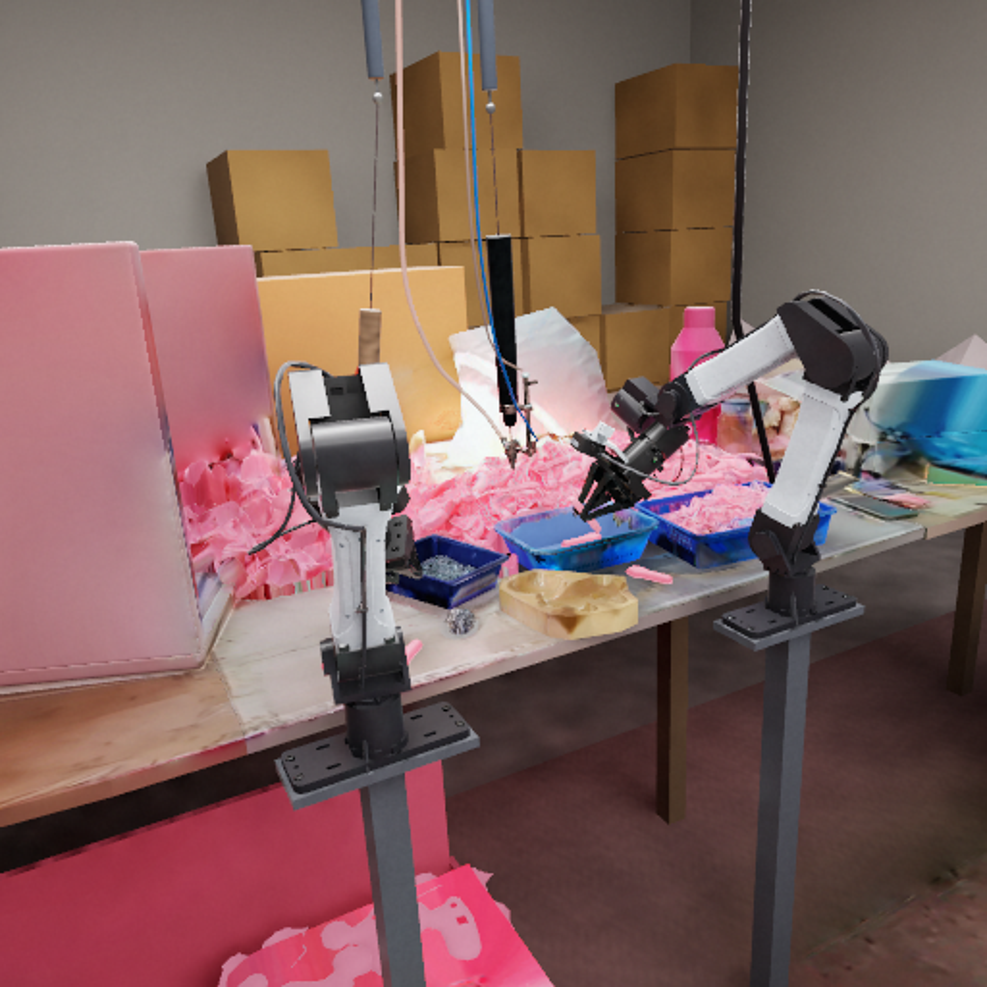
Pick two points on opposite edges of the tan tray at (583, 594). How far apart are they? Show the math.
Real size ~ 20.7 cm
Edge pixels: (499, 600), (637, 610)
Size in the image = sqrt((637 - 499)**2 + (610 - 600)**2) = 138 px
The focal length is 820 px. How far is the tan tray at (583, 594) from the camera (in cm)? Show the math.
Distance = focal length * real size / size in the image = 820 * 20.7 / 138 = 123.0 cm
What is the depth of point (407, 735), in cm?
89.8
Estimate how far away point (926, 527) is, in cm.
149.6
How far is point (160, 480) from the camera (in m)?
1.04
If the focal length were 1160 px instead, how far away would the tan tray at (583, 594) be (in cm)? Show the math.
Distance = focal length * real size / size in the image = 1160 * 20.7 / 138 = 174.0 cm
